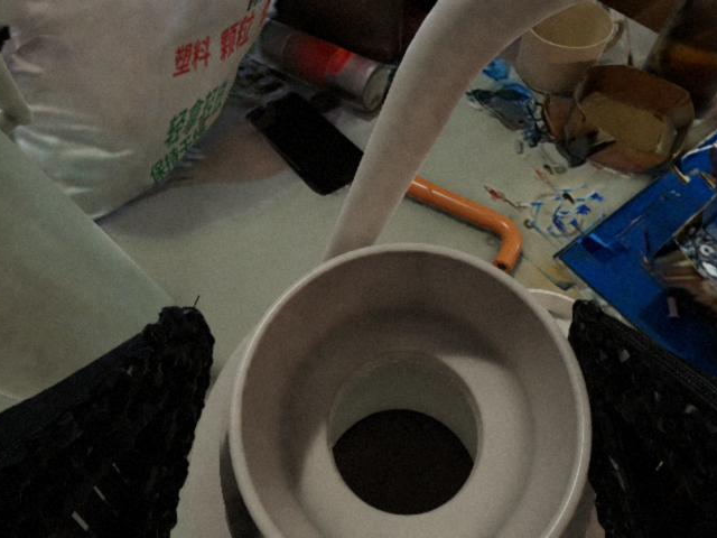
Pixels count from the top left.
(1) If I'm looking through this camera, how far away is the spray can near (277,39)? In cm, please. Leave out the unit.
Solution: 62.5
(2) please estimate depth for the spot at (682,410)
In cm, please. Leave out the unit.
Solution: 6.2
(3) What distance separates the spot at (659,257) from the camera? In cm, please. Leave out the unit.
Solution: 46.0
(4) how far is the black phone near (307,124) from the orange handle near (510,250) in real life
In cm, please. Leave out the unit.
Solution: 31.5
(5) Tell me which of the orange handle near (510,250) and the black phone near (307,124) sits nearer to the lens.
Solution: orange handle
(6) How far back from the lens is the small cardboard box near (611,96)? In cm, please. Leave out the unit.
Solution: 58.9
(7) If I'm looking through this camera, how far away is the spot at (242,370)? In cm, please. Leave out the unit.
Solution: 9.5
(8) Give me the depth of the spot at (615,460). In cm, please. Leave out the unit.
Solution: 8.1
